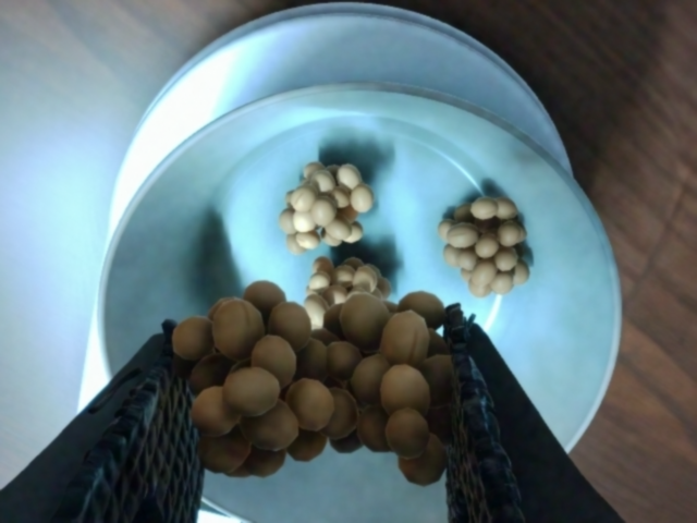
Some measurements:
1. I'm trying to figure out how much farther back pixel (293, 268) is than pixel (578, 354). Any idea? Measure in cm. Answer in JSON.
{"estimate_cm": 2.9}
2. Give me the range from the camera to pixel (86, 111). Measure in cm. Answer in JSON.
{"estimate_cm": 20.2}
3. Judge whether pixel (44, 271) lies more than 40 centimetres away from the camera. Answer in JSON.
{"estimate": false}
4. Pixel (89, 442) — depth? Measure in cm. Answer in JSON.
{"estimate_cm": 6.8}
5. Looking at this photo, what's the depth of pixel (145, 230)? Measure in cm. Answer in JSON.
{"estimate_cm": 13.6}
6. What's the camera's distance to pixel (114, 256)? Measure in cm. Answer in JSON.
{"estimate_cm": 12.9}
7. Distance from pixel (86, 111) to pixel (293, 268)? Measure in cm. Answer in JSON.
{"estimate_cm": 9.3}
